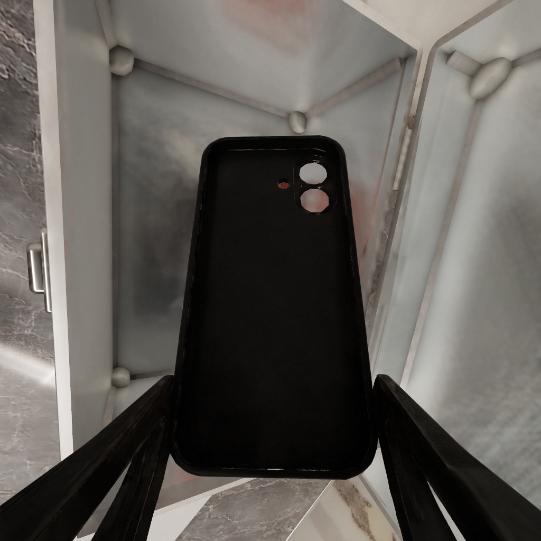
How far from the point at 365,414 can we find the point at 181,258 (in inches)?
6.85

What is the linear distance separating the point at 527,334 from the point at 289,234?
0.400 ft

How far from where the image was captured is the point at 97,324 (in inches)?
5.48

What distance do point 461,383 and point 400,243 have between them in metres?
0.088

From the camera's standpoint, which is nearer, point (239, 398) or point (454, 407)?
point (239, 398)

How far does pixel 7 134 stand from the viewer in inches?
6.01

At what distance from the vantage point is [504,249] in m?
0.125

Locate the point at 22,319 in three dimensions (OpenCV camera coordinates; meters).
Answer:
(-0.180, 0.036, 0.177)

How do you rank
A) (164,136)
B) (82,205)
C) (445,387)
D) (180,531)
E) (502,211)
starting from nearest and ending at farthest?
(82,205) → (502,211) → (445,387) → (164,136) → (180,531)

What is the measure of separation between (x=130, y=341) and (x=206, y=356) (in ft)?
0.461

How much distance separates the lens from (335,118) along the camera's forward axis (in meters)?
0.181

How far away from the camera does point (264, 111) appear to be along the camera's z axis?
20.9 centimetres

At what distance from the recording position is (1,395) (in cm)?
18.3

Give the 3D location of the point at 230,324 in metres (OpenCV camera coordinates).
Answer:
(-0.018, 0.024, 0.107)

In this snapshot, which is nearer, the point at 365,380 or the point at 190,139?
the point at 365,380

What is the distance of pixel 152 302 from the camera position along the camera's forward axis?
207 millimetres

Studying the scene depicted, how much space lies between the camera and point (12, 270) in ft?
0.553
